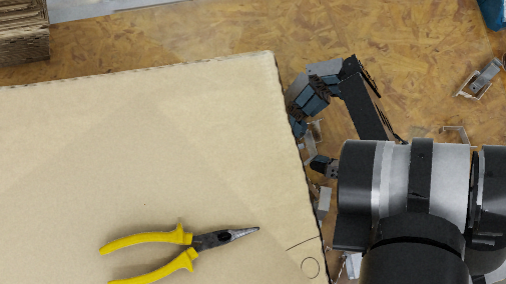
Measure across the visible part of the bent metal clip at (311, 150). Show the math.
Real size ~ 4.6 cm
Endpoints: (311, 131), (311, 161)
Apparent size = 161 - 131 = 30 px
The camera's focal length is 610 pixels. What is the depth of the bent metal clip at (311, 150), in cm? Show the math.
Depth = focal length * real size / apparent size = 610 * 4.6 / 30 = 93.5 cm
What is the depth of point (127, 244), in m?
0.675
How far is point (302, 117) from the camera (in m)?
0.910
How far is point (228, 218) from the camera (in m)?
0.713
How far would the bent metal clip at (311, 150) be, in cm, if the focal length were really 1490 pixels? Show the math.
Depth = focal length * real size / apparent size = 1490 * 4.6 / 30 = 228.5 cm
